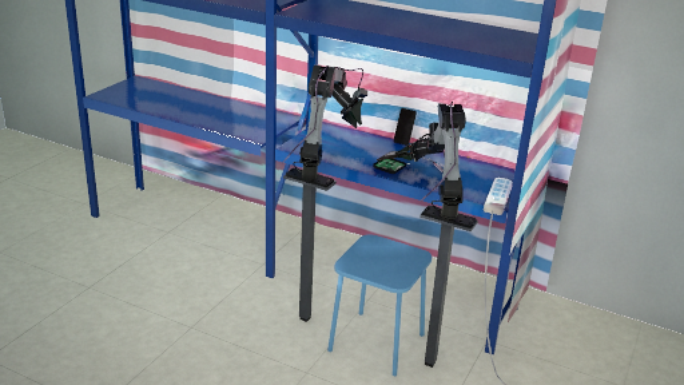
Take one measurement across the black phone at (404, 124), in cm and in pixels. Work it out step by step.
Physical span ≈ 16.5 cm
Edge pixels: (400, 144), (408, 109)
Apparent span = √((408 − 400)² + (144 − 109)²) = 36 px
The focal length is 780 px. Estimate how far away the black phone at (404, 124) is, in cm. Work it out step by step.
Depth = focal length × physical span / apparent span = 780 × 16.5 / 36 = 357.5 cm
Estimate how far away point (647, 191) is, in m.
3.442
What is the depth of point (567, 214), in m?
3.663
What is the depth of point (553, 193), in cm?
347.0
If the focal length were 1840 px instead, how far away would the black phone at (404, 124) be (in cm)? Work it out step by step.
Depth = focal length × physical span / apparent span = 1840 × 16.5 / 36 = 843.3 cm
